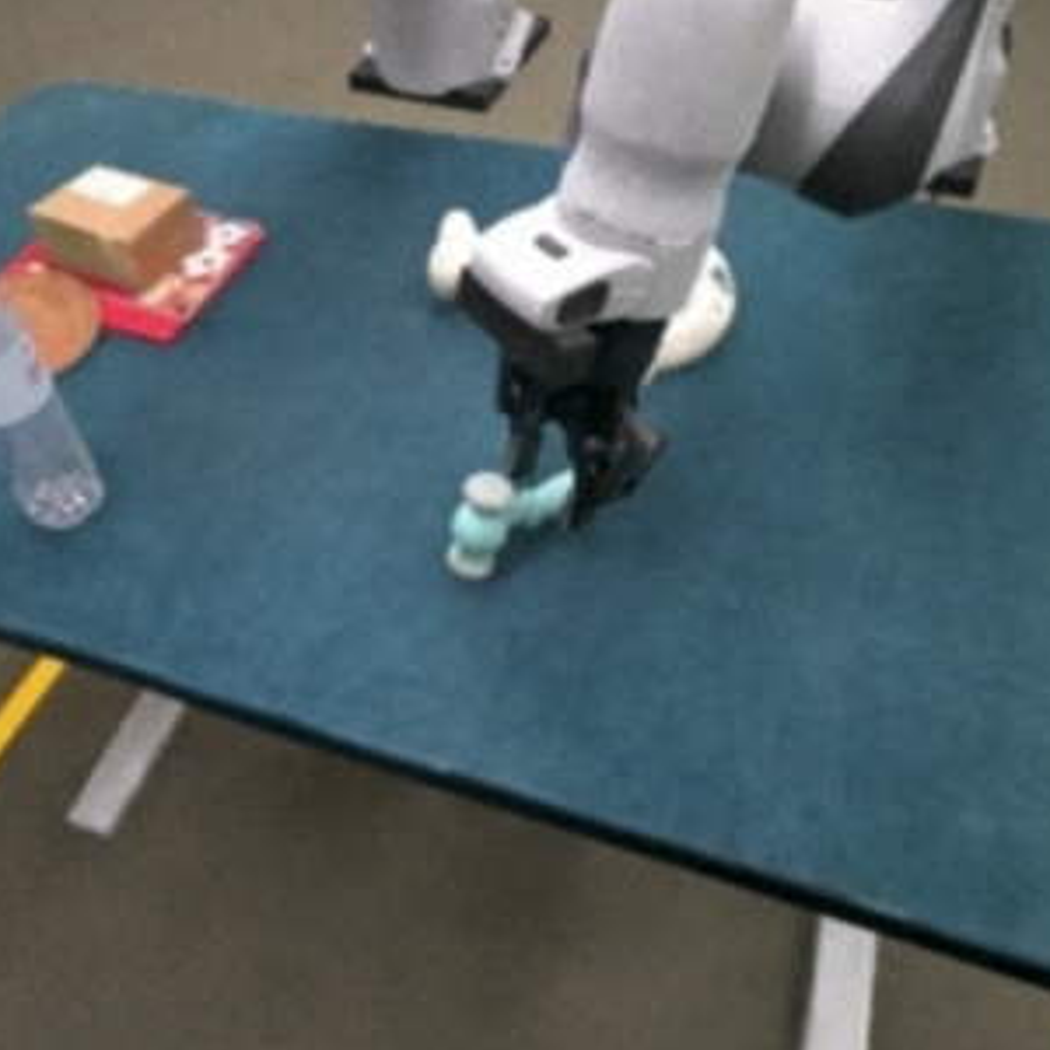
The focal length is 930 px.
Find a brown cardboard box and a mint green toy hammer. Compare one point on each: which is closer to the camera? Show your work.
Brown cardboard box: at (106, 239), depth ≈ 81.9 cm
Mint green toy hammer: at (491, 512), depth ≈ 60.0 cm
Comparison: 60.0 < 81.9
Closer to the camera: mint green toy hammer
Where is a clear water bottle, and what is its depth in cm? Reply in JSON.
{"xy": [29, 432], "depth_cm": 62.7}
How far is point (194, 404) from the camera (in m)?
0.776
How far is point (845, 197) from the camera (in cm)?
49.2
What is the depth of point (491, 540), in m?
0.616
